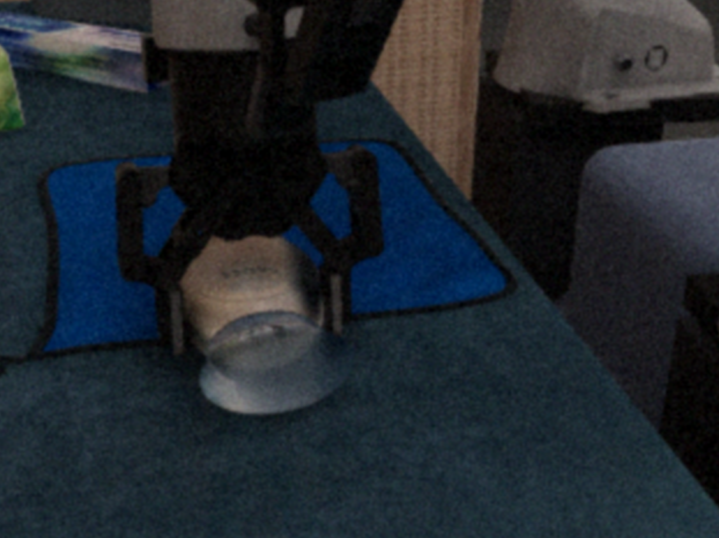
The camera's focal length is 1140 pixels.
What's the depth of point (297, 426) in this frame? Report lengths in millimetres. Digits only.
589
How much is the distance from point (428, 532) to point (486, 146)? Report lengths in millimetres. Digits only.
663
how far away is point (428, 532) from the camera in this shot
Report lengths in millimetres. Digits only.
517
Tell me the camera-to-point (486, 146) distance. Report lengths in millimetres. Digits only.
1127
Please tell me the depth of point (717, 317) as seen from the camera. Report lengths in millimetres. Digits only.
670
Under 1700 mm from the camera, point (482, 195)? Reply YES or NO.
YES
